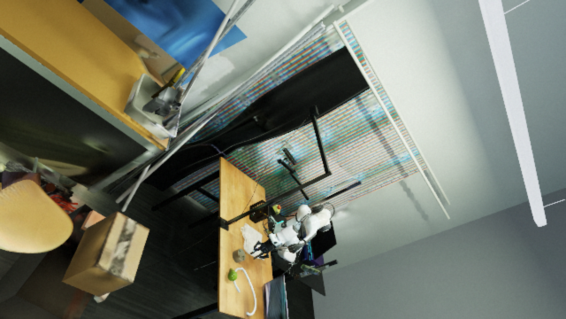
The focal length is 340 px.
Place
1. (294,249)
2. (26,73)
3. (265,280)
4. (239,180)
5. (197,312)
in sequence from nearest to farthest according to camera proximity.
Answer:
(26,73) → (197,312) → (294,249) → (265,280) → (239,180)

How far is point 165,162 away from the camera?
9.775 feet

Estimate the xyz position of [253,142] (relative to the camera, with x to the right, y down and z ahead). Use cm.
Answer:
(-24.8, -14.4, 288.1)

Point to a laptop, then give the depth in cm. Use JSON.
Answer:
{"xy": [273, 300], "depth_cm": 233.6}

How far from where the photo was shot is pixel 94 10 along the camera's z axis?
208.0 cm

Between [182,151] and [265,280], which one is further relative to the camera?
[182,151]

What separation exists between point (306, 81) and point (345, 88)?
297 mm

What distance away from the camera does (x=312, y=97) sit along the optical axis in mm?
2615

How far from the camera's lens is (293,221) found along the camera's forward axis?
3052 millimetres

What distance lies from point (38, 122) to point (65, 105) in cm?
22.8

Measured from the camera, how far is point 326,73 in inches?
97.13

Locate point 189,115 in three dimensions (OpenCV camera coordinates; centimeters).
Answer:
(-76.7, -36.0, 283.3)

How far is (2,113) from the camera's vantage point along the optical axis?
6.176ft

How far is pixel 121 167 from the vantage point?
88.55 inches

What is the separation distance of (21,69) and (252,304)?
1.875 m

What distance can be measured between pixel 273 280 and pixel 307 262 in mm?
1072

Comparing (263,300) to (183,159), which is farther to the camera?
(183,159)

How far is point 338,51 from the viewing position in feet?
7.717
